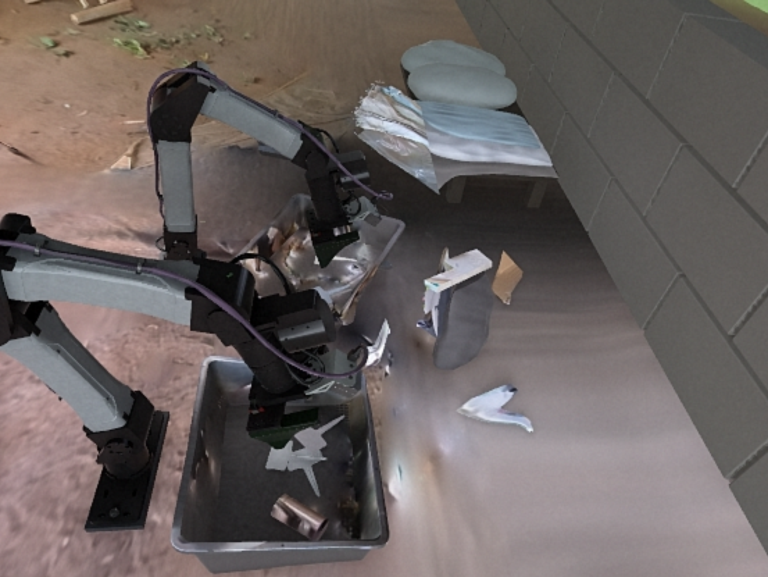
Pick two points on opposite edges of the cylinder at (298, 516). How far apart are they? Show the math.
True span ≈ 8.8 cm
Endpoints: (276, 503), (324, 532)
Span in pixels = √((324 − 276)² + (532 − 503)²) = 56 px
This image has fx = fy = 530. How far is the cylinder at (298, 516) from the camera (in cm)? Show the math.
Distance from the camera = focal length × true span / span in pixels = 530 × 8.8 / 56 = 83.3 cm
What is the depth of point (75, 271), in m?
0.558
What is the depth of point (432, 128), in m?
1.514
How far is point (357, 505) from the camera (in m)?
0.885
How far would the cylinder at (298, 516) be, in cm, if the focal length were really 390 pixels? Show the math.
Distance from the camera = focal length × true span / span in pixels = 390 × 8.8 / 56 = 61.3 cm
